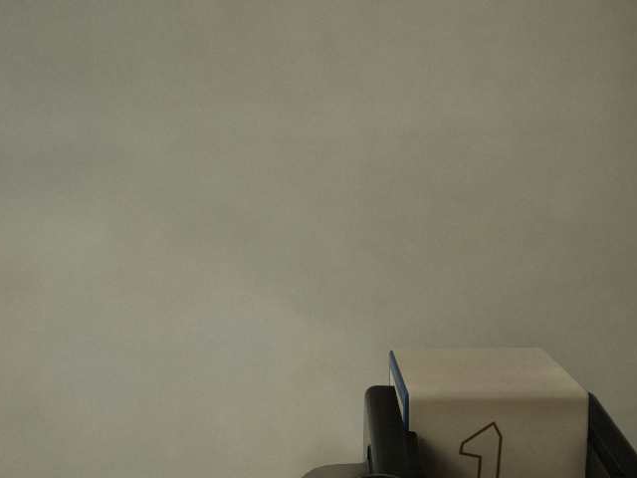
Q1. Estimate the camera's range to the point at (x=539, y=141). Give it in centimeters.
A1. Depth: 25.3cm.

Q2. What's the depth to the point at (x=534, y=289) in centimeters?
A2. Approximately 26.0cm.

Q3. how about the point at (x=341, y=399), is it farther than 10cm from the camera
Write 1 for yes and 0 for no.
A3. 1

